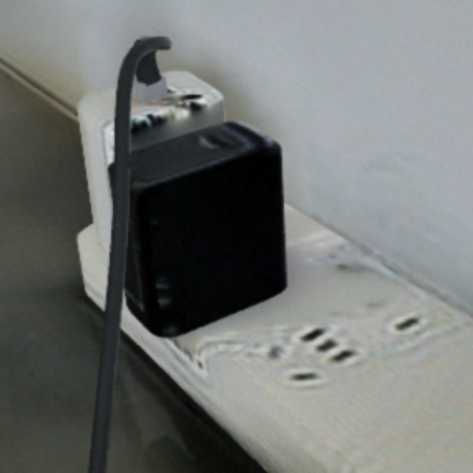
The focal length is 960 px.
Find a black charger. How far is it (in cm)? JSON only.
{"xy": [228, 195], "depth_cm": 27.7}
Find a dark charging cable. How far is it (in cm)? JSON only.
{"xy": [117, 269], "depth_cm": 23.2}
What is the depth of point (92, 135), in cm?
31.3
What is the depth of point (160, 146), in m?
0.288
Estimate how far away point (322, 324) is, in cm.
28.9
